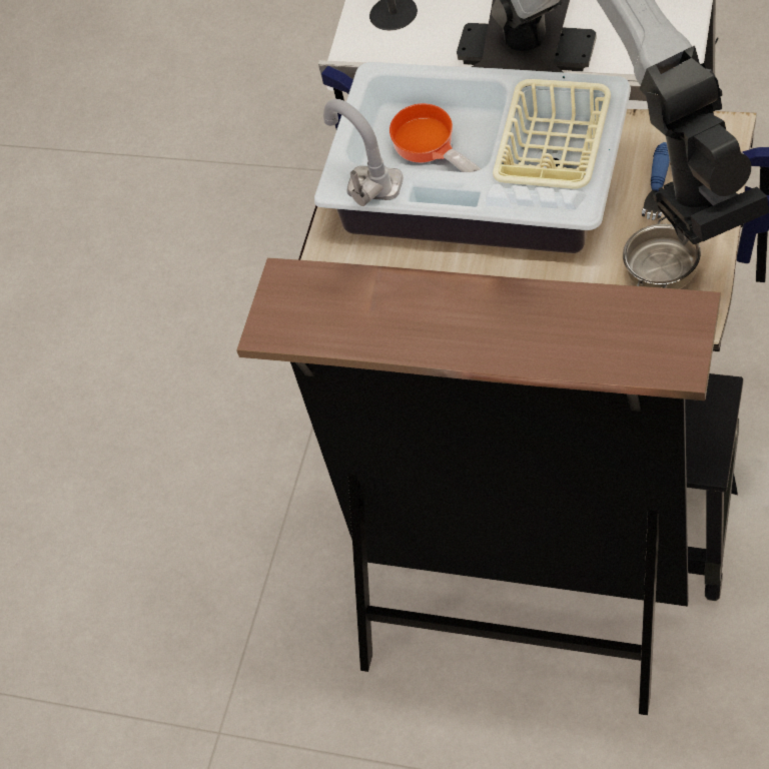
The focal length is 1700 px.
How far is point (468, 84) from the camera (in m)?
2.408
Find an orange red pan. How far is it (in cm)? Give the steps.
Location: (420, 126)
Edges: (406, 160), (451, 133)
Span in pixels = √((451 − 406)² + (160 − 133)²) = 52 px
Real span ≈ 7.3 cm
Distance = focal length × real span / span in pixels = 1700 × 7.3 / 52 = 238.7 cm
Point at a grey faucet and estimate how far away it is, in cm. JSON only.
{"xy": [377, 178], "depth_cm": 226.6}
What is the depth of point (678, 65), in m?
2.023
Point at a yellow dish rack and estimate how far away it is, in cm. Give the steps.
Location: (569, 180)
Edges: (505, 122), (599, 144)
Span in pixels = √((599 − 505)² + (144 − 122)²) = 97 px
Real span ≈ 13.6 cm
Distance = focal length × real span / span in pixels = 1700 × 13.6 / 97 = 238.4 cm
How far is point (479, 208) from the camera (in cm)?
226.2
